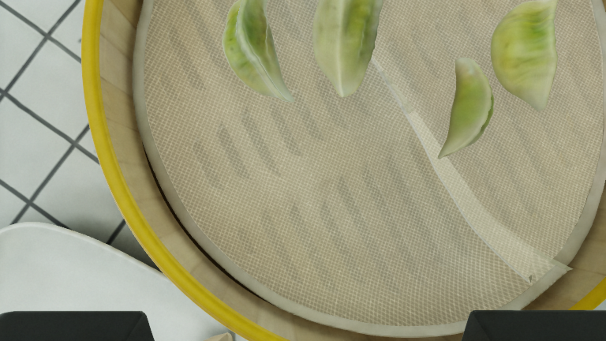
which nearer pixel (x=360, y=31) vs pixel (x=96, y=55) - pixel (x=96, y=55)
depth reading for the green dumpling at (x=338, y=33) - 17.9cm
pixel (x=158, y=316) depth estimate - 21.2cm
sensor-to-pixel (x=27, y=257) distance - 19.9cm
